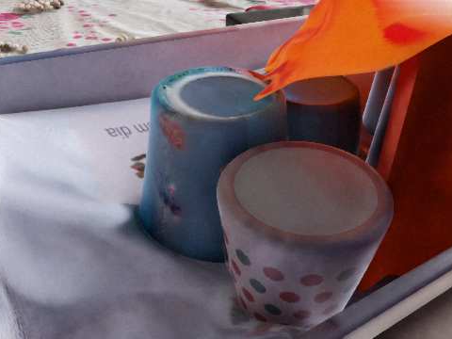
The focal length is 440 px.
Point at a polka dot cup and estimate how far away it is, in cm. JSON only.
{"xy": [319, 248], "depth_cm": 14.1}
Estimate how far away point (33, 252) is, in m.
0.199
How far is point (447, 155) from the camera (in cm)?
17.0
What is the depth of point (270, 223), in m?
0.148
